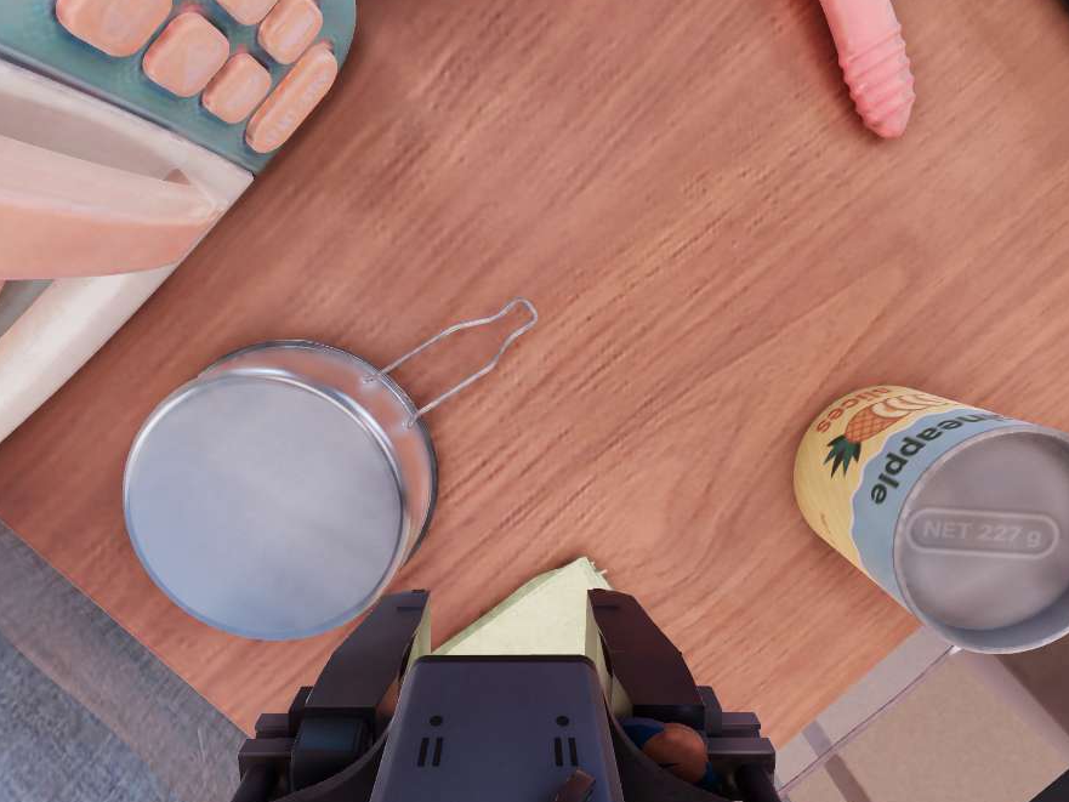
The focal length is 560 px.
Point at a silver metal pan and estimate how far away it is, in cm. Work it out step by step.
Position in the image: (272, 539)
Edges: (199, 374), (437, 498)
Span in the image = √((437 - 199)² + (498 - 374)²) = 268 px
True span ≈ 8.7 cm
Distance = focal length × true span / span in the image = 560 × 8.7 / 268 = 18.2 cm
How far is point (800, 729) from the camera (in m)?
0.220
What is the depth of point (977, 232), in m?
0.200
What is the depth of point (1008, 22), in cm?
19.2
